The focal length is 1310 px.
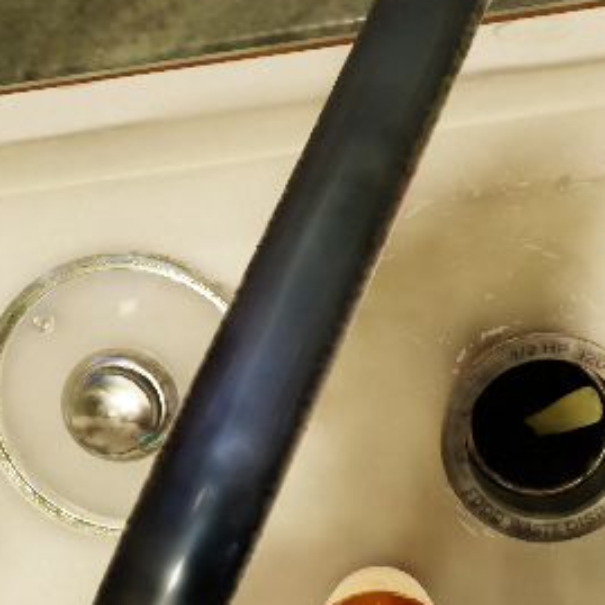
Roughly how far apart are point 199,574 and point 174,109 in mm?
316

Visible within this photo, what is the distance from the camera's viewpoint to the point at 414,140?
250mm

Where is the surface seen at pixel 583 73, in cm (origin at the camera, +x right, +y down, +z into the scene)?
(10.7, -8.7, 50.5)

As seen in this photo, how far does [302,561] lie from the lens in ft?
2.33

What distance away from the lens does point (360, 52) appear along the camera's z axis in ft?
0.84

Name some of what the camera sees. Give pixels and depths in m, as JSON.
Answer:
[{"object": "faucet spout", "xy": [271, 396], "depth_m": 0.218}]

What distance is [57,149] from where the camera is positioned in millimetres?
526

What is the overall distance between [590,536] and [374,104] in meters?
0.50

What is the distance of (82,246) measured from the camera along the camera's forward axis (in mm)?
690

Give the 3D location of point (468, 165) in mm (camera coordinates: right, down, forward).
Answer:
(85, -69, 674)

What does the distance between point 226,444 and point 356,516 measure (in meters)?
0.50

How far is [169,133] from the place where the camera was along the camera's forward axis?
52.3cm

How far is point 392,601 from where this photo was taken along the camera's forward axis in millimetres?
705

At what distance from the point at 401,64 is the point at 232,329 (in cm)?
6.5

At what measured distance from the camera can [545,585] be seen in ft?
2.31
